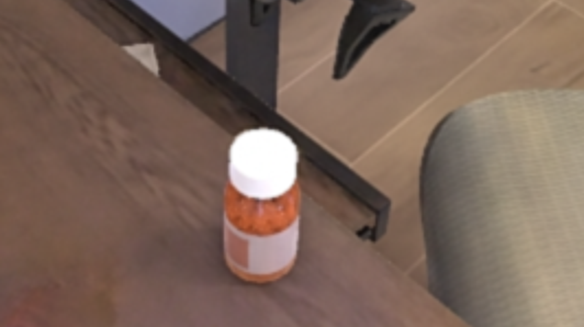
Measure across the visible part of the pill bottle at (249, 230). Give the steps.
True size ≈ 4.6 cm
Edge pixels: (223, 230), (298, 230)
Size in pixels = 298 - 223 = 75 px
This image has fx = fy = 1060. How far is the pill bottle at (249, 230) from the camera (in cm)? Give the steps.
Distance = focal length × true size / size in pixels = 1060 × 4.6 / 75 = 65.0 cm
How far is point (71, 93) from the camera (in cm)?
78.7
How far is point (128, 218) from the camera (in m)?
0.709
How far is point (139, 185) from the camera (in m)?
0.730
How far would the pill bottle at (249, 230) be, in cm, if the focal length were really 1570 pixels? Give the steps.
Distance = focal length × true size / size in pixels = 1570 × 4.6 / 75 = 96.3 cm
